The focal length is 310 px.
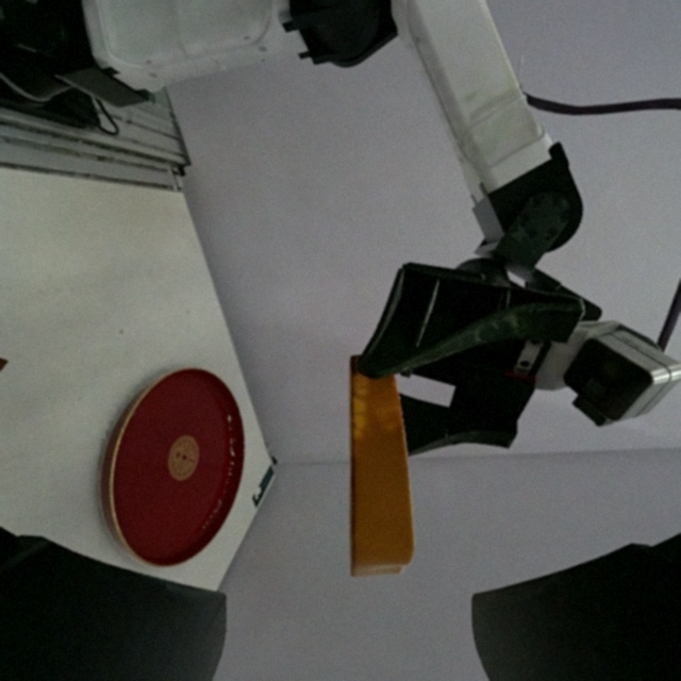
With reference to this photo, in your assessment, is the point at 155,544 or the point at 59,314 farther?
the point at 155,544

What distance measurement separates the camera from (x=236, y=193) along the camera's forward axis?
0.666 metres

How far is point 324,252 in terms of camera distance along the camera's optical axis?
2.231 feet

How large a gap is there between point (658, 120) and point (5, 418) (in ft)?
3.208

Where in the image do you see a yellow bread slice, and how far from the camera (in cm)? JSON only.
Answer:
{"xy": [387, 533], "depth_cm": 11.3}

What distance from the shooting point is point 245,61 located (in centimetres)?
30.2

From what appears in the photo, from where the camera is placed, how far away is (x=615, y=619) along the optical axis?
4.1 cm

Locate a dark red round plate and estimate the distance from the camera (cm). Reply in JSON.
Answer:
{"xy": [179, 468], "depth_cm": 52.0}

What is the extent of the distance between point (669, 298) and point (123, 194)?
38.59 inches

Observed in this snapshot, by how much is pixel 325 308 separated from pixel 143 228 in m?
0.373

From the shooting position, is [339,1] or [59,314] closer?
[339,1]

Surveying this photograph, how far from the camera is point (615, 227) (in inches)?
22.50

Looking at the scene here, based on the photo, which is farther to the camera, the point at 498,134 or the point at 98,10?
the point at 98,10

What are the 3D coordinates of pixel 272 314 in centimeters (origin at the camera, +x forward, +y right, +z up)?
(75.5, -16.2, 6.3)

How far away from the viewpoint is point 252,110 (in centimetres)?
60.5

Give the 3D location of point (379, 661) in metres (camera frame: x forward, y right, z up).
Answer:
(0.460, 0.057, -0.470)

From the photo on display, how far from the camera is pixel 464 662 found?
44.0 cm

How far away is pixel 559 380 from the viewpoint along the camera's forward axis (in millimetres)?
222

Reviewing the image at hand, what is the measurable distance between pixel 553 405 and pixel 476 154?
2.194 ft
